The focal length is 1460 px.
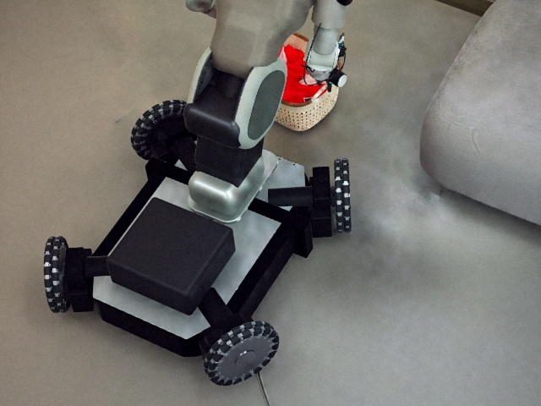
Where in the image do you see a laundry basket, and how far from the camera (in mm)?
(297,109), 4189 mm

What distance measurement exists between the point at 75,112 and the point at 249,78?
2.878 feet

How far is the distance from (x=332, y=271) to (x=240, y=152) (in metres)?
0.432

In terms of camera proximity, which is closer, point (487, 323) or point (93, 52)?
point (487, 323)

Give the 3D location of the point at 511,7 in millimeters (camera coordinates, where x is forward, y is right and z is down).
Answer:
(4059, 671, -544)

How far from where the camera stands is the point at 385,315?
3891 millimetres

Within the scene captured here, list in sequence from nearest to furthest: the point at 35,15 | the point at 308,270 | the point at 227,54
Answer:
the point at 227,54, the point at 308,270, the point at 35,15

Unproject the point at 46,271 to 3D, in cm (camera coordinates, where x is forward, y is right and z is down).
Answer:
(381.6, -58.7, 17.8)

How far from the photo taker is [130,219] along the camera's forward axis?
3980 millimetres

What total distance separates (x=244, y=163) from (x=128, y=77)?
75.9cm

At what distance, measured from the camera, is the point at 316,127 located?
14.125 ft

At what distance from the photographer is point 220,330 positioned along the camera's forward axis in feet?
12.148

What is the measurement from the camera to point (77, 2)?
4.694 m

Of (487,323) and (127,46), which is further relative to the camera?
(127,46)

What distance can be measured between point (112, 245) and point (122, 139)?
499 millimetres

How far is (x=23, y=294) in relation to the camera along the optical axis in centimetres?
401.6

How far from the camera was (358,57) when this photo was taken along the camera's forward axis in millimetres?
4463

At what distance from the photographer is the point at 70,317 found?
3.959m
